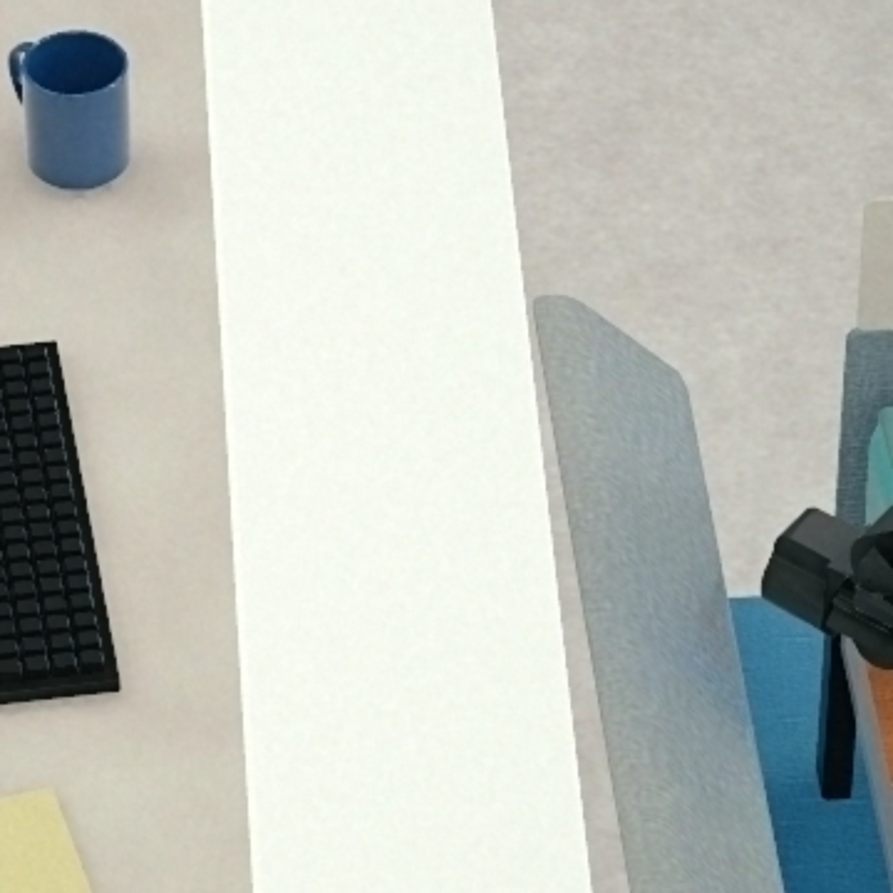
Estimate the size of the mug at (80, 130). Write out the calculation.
Physical span: about 12.0 cm
Endpoints: (62, 32), (92, 190)
Apparent span = sqrt((92 - 62)^2 + (190 - 32)^2) = 161 px
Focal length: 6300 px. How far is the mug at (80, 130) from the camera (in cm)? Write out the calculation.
Depth = focal length * physical span / apparent span = 6300 * 12.0 / 161 = 469.6 cm
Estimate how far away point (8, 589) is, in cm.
438.9
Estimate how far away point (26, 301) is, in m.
4.636
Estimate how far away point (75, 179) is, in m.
4.714
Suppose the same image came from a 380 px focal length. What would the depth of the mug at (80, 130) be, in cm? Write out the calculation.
Depth = focal length * physical span / apparent span = 380 * 12.0 / 161 = 28.3 cm
